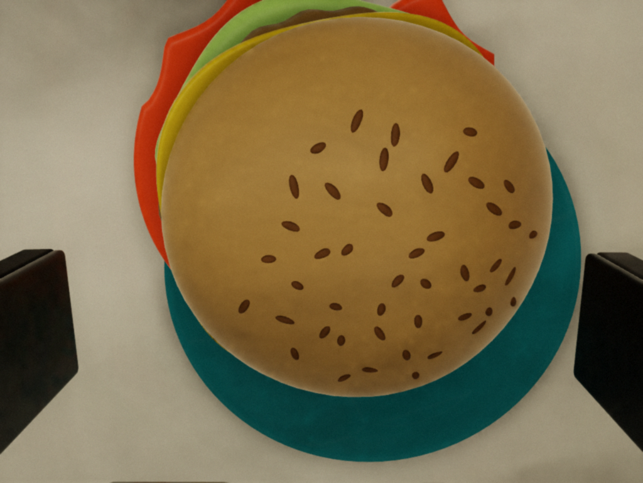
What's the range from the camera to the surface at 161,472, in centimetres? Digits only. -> 17.4
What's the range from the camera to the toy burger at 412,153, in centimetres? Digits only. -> 8.1
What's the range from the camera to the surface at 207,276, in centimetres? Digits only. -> 9.4
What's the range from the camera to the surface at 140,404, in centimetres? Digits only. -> 16.9
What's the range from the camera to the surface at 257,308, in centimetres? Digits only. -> 9.3
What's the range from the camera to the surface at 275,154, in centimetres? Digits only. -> 8.5
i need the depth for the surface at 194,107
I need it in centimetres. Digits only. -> 9.4
